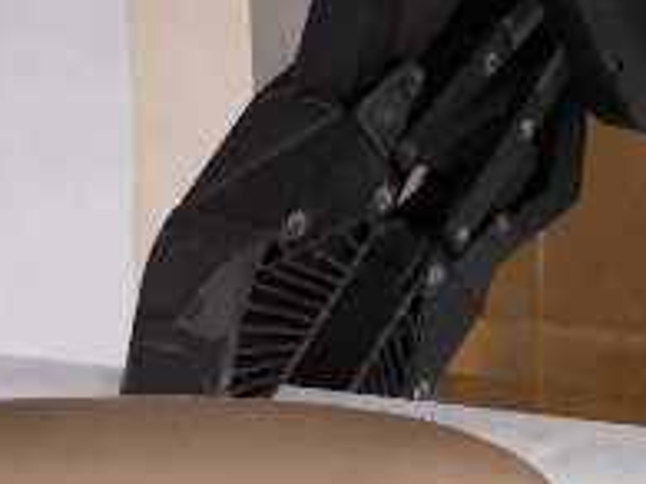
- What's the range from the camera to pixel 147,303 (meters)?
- I'd say 0.300 m.
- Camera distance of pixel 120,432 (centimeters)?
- It's 17.3 cm away.
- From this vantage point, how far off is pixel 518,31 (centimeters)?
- Depth: 32.8 cm.
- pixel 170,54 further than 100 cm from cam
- no
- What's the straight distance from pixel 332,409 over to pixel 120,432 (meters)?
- Somewhere around 0.023 m.
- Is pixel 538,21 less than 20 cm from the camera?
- no
